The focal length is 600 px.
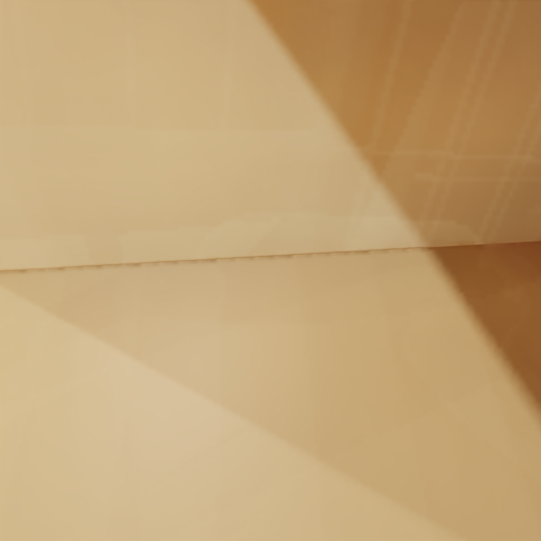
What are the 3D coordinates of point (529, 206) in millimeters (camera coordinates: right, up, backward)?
(150, 37, -345)

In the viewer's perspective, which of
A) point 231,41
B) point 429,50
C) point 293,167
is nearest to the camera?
point 231,41

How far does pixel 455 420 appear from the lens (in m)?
0.255

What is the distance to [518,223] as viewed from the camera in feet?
1.157

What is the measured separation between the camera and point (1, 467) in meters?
0.215

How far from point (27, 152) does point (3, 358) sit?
0.289 ft

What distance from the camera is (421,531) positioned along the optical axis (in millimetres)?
215

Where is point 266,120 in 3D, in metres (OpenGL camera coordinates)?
(-0.002, 0.068, -0.271)

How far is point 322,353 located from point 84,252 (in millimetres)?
127

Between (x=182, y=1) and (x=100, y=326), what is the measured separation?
14.3 centimetres

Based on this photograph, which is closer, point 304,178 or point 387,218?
point 304,178

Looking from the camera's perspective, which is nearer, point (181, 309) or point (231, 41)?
point (231, 41)

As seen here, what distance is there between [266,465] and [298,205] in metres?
0.134

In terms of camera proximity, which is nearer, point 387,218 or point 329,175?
point 329,175

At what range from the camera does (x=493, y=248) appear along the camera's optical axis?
1.170 ft

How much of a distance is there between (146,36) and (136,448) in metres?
0.160

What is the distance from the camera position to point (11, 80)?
23.4 centimetres

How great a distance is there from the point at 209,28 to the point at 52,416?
166 mm

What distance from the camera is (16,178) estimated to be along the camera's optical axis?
262 mm

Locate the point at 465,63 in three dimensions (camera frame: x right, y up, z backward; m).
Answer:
(0.090, 0.096, -0.275)

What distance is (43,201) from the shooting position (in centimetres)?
27.2

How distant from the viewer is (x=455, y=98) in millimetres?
286

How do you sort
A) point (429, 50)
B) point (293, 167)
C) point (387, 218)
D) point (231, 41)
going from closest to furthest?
point (231, 41)
point (429, 50)
point (293, 167)
point (387, 218)
